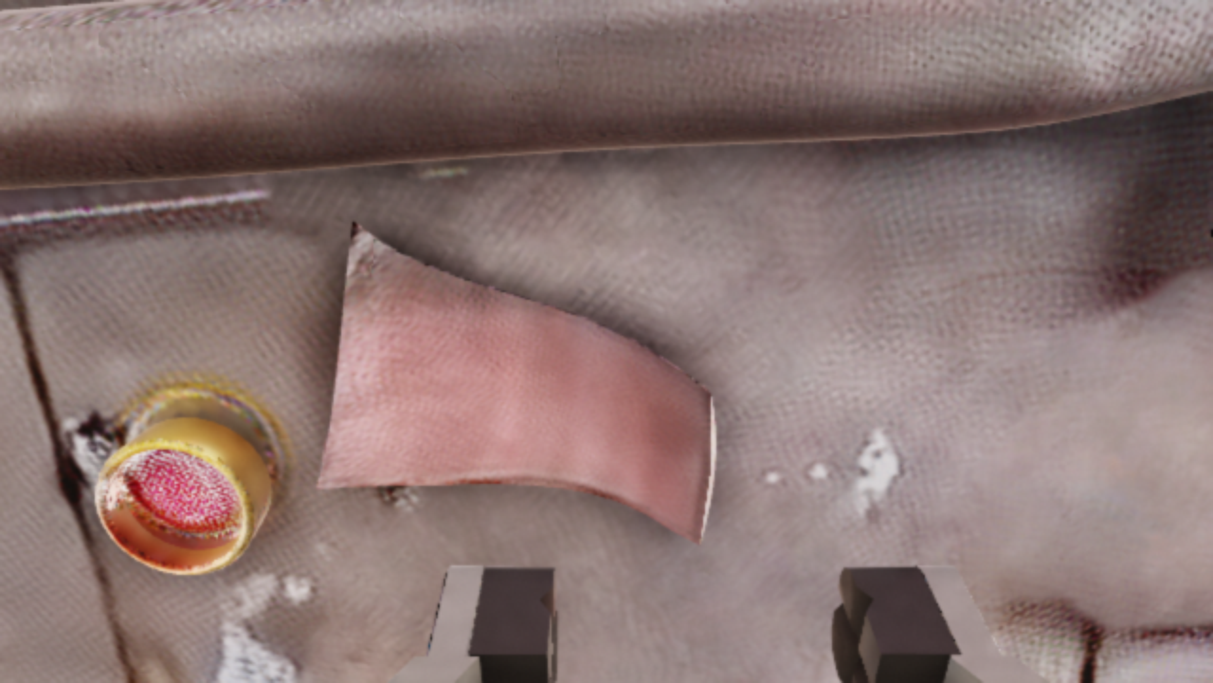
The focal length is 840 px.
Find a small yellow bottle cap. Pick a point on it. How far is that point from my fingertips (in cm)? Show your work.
Where the fingertips would meet: at (695, 593), depth ≈ 12.1 cm
Small yellow bottle cap: at (165, 494), depth ≈ 18.3 cm
Forward = object depth - fingertip depth = 18.3 - 12.1 = 6.2 cm
Right of the fingertips ≈ -10.9 cm
Down from the fingertips ≈ -0.3 cm
Distance = sqrt(forward^2 + right^2 + down^2) = sqrt(6.2^2 + (-10.9)^2 + (-0.3)^2) = 12.5 cm
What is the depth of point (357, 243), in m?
0.157
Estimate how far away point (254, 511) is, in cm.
17.7
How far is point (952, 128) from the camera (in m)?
0.135
